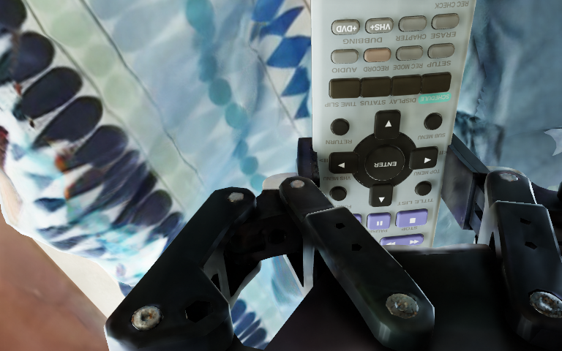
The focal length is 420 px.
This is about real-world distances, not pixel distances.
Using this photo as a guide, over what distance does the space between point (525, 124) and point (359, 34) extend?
0.264 m

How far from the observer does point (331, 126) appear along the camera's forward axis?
5.68 inches

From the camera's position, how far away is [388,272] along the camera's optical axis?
0.083 metres

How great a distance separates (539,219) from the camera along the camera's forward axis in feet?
0.318

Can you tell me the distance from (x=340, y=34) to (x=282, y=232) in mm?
63

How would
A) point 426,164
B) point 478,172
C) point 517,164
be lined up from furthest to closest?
point 517,164 → point 426,164 → point 478,172

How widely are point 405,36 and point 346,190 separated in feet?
0.191

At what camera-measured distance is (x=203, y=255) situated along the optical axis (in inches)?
3.83

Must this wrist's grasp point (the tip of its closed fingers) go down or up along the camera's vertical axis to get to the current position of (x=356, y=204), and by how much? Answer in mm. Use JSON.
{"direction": "down", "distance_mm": 20}

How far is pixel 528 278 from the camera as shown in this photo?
8.0cm

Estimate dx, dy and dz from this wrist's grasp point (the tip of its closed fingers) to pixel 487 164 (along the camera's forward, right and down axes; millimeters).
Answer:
(173, 133, 0)

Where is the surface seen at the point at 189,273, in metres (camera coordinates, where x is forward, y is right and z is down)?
(0.092, -0.020, 0.022)

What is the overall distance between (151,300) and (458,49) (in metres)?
0.116

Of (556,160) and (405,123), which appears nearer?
(405,123)

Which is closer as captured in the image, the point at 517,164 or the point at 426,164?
the point at 426,164

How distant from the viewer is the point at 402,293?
0.078 m

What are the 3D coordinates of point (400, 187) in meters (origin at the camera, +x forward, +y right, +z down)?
(0.158, 0.045, 0.005)

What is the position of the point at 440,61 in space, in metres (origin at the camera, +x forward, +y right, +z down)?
(0.134, 0.051, -0.037)

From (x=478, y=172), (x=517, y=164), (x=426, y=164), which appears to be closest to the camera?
(x=478, y=172)

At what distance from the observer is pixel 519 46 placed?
11.67 inches

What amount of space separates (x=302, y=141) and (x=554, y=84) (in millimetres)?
253

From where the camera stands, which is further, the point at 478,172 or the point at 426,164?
the point at 426,164

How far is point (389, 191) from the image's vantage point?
0.514 feet

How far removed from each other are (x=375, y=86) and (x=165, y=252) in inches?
3.27

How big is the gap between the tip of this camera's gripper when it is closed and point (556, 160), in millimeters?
271

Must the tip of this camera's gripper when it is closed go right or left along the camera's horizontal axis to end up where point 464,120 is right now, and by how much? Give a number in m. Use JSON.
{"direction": "right", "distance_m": 0.105}

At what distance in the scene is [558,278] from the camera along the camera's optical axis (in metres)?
0.080
